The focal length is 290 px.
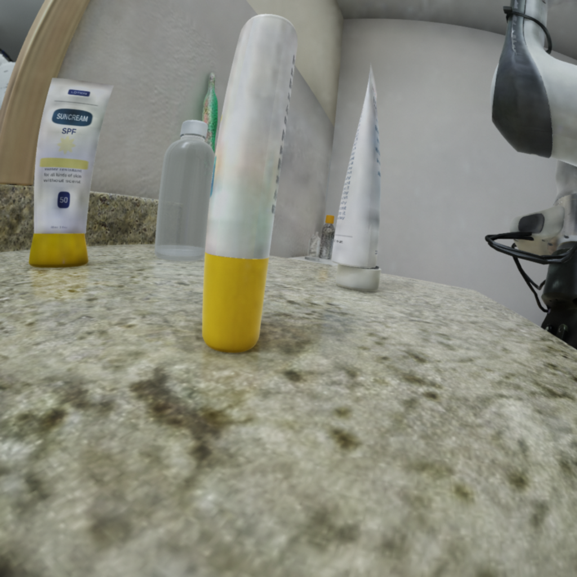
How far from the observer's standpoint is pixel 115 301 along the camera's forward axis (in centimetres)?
12.3

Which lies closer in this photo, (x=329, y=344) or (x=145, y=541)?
(x=145, y=541)

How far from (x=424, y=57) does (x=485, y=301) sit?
70.13 inches

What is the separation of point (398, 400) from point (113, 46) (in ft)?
1.81

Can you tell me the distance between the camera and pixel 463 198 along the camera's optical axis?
1.29 m

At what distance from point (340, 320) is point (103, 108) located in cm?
25.9

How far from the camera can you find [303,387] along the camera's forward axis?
73mm

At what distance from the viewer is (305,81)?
0.98 metres

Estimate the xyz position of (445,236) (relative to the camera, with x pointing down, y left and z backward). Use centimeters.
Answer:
(-27.4, -82.5, -135.9)

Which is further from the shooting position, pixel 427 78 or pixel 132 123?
pixel 427 78

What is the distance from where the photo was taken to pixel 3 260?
181 mm

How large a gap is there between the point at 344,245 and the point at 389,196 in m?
1.39

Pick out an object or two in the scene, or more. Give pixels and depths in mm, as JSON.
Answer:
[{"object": "white tube", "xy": [269, 63], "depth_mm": 70}]

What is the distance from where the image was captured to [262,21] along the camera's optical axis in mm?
66

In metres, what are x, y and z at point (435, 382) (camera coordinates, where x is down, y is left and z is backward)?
(0.030, -0.046, -0.080)

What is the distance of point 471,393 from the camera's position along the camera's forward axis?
73mm

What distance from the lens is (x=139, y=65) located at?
34.2cm

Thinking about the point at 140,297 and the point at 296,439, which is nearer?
the point at 296,439
